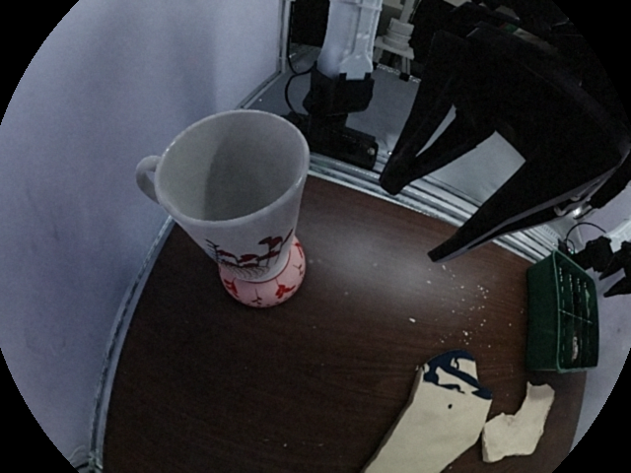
closer: the white mug at (217, 159) or the plain cream slab at (489, 431): The white mug.
depth order the spot at pixel (398, 110) vs the cream navy slab at (433, 435) - farther: The spot at pixel (398, 110).
the green compartment box at (549, 331) z-depth: 0.22 m.
sensor-to-spot at pixel (144, 380) distance: 0.20 m.
